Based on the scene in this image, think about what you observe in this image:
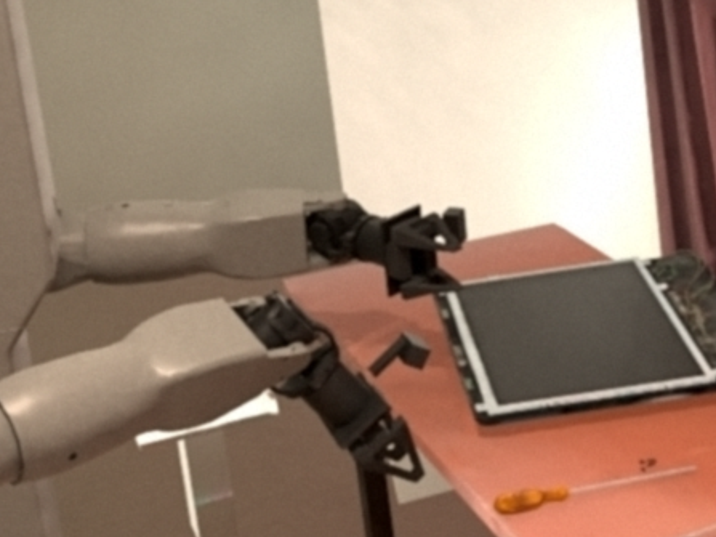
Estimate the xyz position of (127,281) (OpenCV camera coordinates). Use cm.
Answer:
(-29.2, 1.6, 286.9)

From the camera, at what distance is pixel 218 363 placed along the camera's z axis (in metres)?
2.22

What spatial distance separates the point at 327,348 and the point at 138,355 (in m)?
0.23

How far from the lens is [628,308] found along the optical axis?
2886 millimetres

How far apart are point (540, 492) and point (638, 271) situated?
657 mm

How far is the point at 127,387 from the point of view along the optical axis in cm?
218.7

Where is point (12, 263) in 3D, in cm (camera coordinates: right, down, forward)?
(-37.0, -0.5, 242.8)

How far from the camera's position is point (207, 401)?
7.380 ft

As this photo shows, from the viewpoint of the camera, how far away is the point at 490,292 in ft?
9.87

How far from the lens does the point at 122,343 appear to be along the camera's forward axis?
2.23 m

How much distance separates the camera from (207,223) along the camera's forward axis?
2845mm

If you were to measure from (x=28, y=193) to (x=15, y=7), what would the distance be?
0.664 feet

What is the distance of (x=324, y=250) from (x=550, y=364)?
0.34 meters

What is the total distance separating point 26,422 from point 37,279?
33.3 centimetres

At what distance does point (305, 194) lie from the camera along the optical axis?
9.431 feet

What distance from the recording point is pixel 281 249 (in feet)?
9.36

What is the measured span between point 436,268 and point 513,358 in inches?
5.88

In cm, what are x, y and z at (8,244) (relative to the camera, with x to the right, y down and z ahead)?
(-37.2, -2.6, 242.1)
